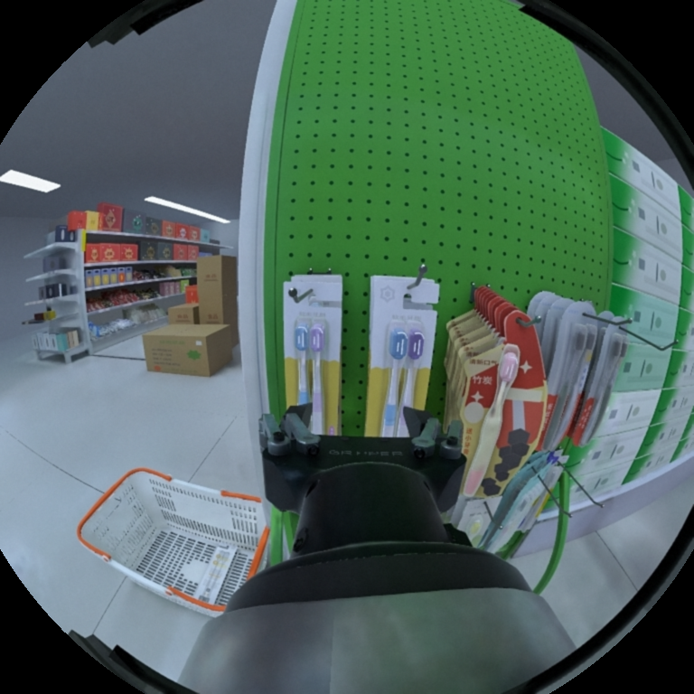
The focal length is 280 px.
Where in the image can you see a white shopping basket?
(177, 559)

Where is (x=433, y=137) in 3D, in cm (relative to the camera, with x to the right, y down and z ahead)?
(12.1, -29.3, 29.7)

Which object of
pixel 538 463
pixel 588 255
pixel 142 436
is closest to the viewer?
pixel 588 255

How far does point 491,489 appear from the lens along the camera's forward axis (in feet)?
0.918

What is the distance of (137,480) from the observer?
0.625m

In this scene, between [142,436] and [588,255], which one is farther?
[142,436]

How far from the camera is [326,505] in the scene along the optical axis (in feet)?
0.223

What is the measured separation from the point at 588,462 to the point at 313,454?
79.4 centimetres

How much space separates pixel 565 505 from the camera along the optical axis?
387mm

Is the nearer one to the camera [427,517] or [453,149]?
[427,517]

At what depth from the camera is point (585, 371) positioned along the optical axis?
290 millimetres

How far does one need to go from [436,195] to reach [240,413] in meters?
1.529

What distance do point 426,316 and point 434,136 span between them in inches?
10.76

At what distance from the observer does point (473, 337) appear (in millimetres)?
295

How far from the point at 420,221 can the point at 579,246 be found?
29.3cm

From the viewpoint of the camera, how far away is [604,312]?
0.287m

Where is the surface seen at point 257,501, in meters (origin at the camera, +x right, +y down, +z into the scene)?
(-0.232, 0.401, 0.619)

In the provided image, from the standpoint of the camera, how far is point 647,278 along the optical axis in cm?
35.8

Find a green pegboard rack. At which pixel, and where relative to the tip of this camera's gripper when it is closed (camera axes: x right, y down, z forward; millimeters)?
(448, 153), offset (133, -321, 73)
